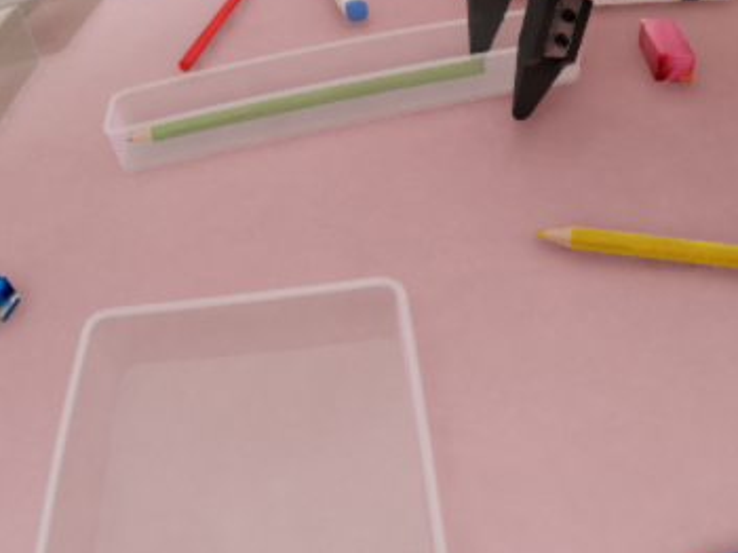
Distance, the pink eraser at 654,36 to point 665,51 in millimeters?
15 millimeters

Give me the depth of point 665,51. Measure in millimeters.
265 millimeters

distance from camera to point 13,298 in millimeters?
217 millimeters

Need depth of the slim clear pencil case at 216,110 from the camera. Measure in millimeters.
254 millimeters

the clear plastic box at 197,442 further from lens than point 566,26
no

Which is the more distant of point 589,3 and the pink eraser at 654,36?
the pink eraser at 654,36

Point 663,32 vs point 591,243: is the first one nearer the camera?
no

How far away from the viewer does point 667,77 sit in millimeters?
272 millimeters

